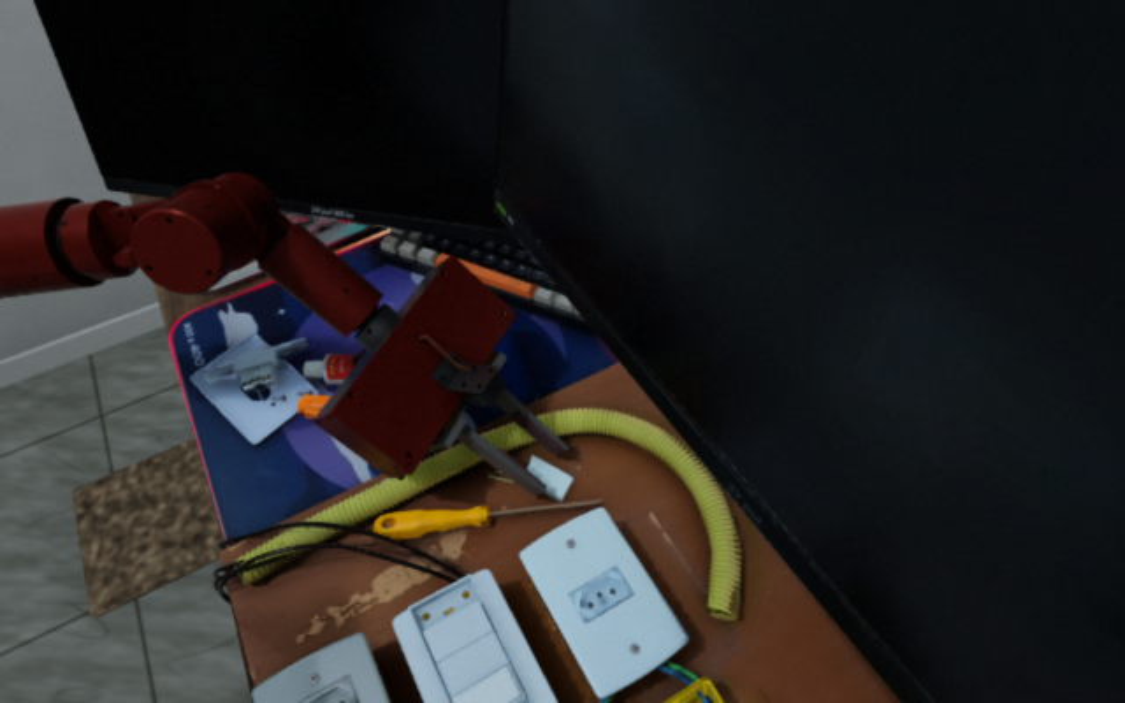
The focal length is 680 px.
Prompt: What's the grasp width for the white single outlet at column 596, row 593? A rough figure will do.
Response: 3 inches

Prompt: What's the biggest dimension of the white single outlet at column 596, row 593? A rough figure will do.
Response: 5 inches

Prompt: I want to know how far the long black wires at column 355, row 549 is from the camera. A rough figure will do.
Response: 20 inches

